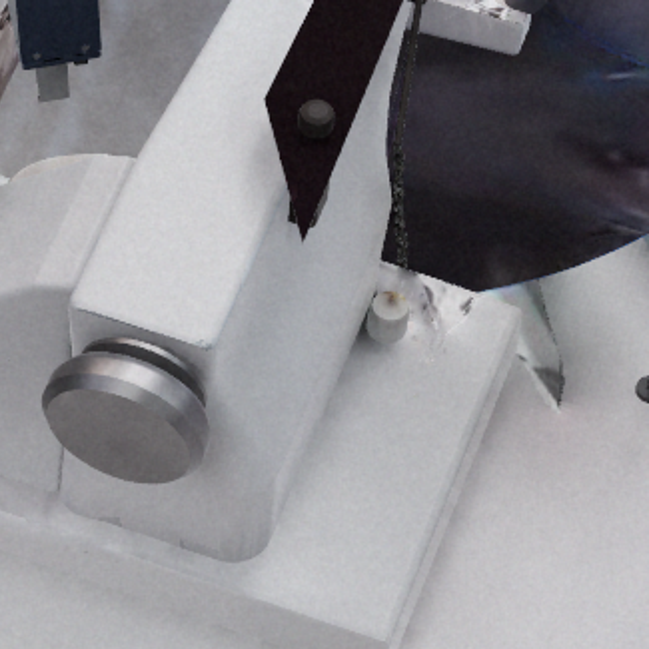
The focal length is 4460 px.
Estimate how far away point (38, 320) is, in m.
2.27
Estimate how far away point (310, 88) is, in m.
2.24
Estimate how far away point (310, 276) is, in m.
2.31
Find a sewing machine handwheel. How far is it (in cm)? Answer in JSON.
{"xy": [112, 402], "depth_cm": 218.5}
